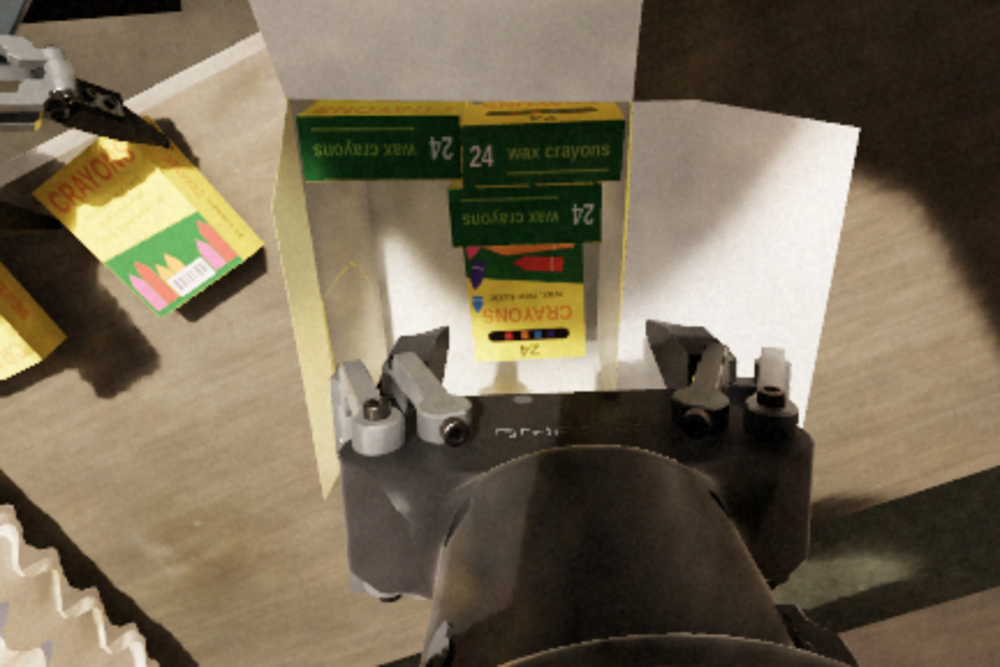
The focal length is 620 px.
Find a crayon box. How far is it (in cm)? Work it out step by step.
Position in the image: (144, 225)
Edges: (101, 260), (198, 172)
Apparent size = √((198 − 101)² + (260 − 172)²) = 131 px
Physical size ≈ 7.4 cm
Distance = focal length × physical size / apparent size = 620 × 7.4 / 131 = 35.0 cm
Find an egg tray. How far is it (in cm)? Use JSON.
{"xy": [35, 617], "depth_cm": 43.9}
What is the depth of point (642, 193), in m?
0.263
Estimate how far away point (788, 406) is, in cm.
11.9
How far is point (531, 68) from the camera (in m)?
0.241
